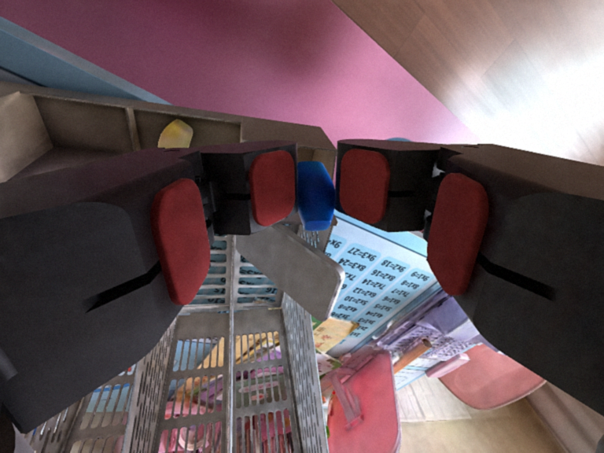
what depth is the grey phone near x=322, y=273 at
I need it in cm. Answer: 24.2 cm
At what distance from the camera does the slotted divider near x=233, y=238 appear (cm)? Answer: 21.6 cm
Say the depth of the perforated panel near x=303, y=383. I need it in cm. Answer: 30.0 cm
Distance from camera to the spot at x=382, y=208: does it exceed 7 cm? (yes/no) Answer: yes
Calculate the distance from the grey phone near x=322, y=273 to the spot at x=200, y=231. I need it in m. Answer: 0.171 m
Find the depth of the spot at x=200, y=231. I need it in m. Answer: 0.085 m
